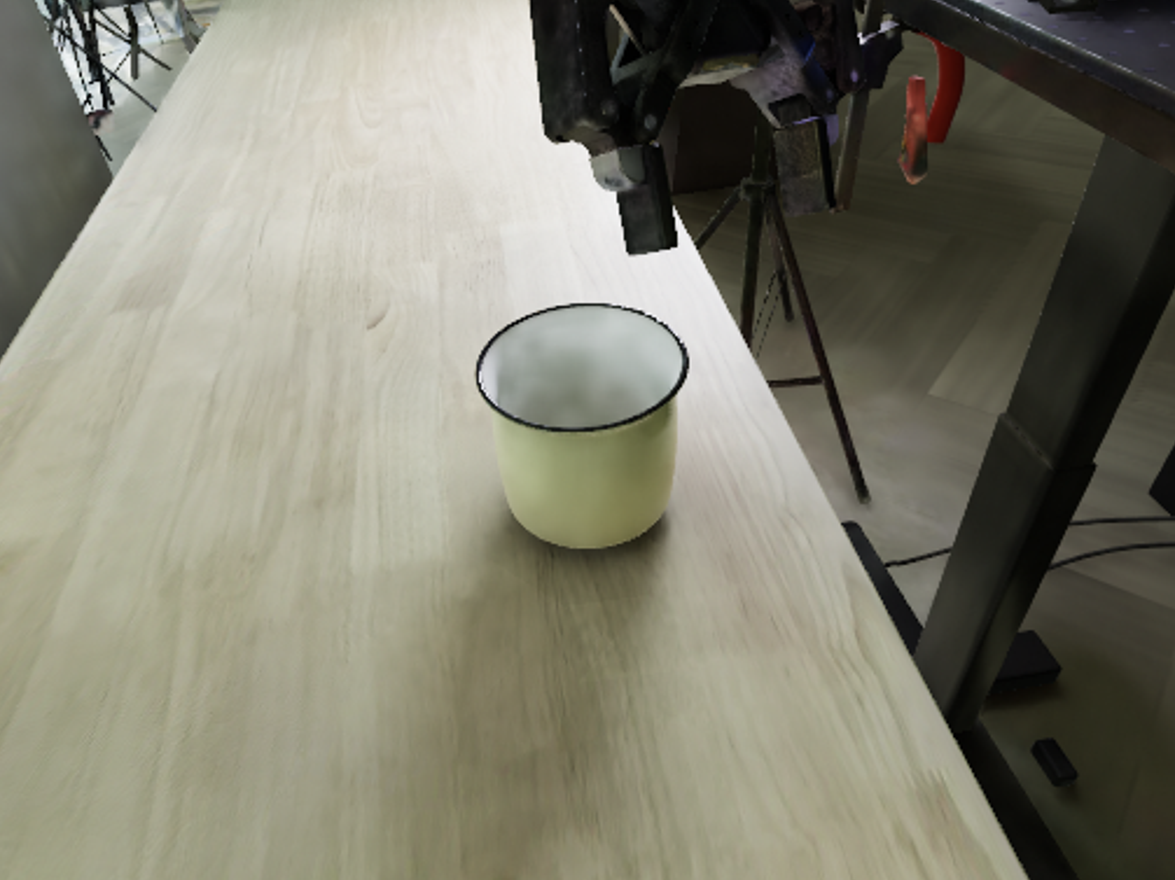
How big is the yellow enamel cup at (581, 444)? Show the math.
True size ~ 12.0 cm
Opposite edges: (581, 303), (581, 548)
Size in pixels = 548 - 303 = 245 px
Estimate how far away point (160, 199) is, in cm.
79.1
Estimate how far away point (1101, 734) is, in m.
0.998
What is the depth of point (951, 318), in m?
1.623
